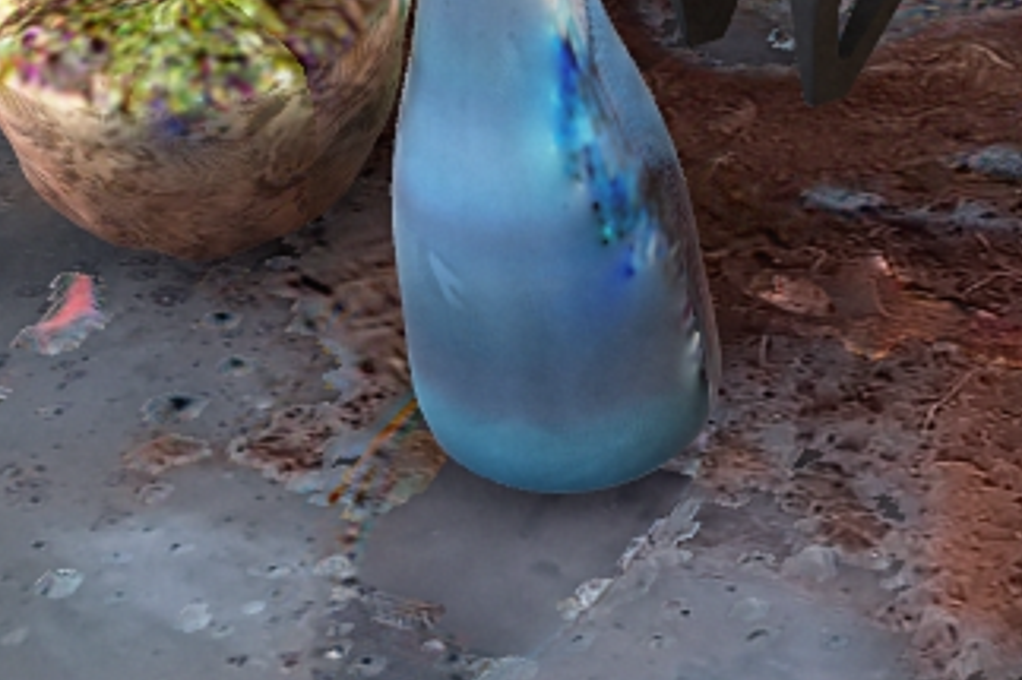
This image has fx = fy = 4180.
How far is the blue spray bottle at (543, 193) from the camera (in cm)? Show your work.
True size ≈ 8.0 cm
Endpoints: (392, 219), (683, 171)
Size in pixels = sqrt((683 - 392)^2 + (219 - 171)^2) = 295 px
Depth = focal length * true size / size in pixels = 4180 * 8.0 / 295 = 113.4 cm
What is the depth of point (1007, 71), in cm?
129.5
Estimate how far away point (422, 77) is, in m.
1.123
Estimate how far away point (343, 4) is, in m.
1.247
